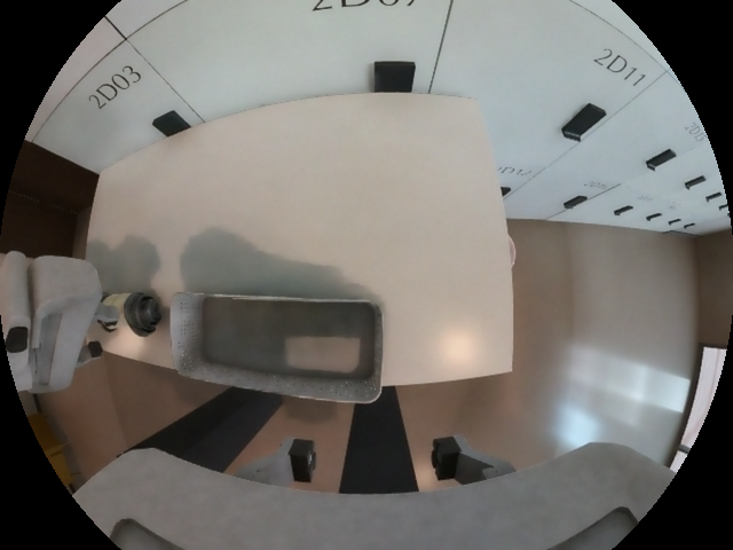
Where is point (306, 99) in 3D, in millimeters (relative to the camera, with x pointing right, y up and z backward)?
(-90, 263, -309)

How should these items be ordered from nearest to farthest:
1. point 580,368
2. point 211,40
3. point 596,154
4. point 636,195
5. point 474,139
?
point 211,40
point 474,139
point 596,154
point 636,195
point 580,368

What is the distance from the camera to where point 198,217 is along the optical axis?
0.30 metres

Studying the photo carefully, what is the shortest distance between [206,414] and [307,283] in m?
0.65

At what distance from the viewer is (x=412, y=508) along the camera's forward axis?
0.05m

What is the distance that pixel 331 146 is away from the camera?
0.30 m

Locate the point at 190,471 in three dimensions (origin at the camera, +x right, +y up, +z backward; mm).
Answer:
(-62, -69, -54)

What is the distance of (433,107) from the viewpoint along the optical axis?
30.3cm

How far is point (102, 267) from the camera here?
0.995ft

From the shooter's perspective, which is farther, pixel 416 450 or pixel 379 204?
pixel 416 450

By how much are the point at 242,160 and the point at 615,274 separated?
6.000ft

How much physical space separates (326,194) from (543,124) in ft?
1.46

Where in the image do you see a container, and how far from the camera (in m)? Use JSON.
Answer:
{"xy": [298, 364], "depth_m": 0.279}

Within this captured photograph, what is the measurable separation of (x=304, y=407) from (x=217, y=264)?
94.6 centimetres

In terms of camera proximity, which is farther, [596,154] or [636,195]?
[636,195]

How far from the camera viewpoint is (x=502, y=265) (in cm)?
28.4

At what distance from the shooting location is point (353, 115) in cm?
30.4

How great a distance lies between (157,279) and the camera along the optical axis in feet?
0.97
